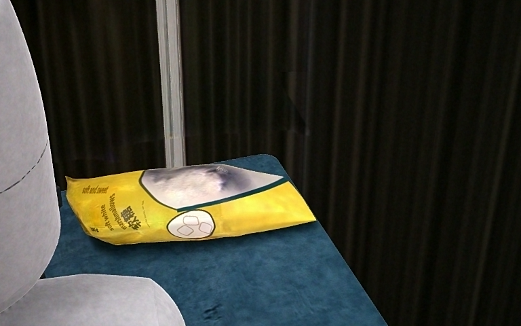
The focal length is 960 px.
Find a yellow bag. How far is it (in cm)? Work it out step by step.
Position in the image: (241, 197)
Edges: (74, 213), (299, 194)
Apparent span = √((299 − 74)² + (213 − 194)²) = 226 px
Physical span ≈ 30.6 cm
Distance = focal length × physical span / apparent span = 960 × 30.6 / 226 = 130.0 cm
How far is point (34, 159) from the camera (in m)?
0.504
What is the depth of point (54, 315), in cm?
61.0
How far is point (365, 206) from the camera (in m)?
1.712
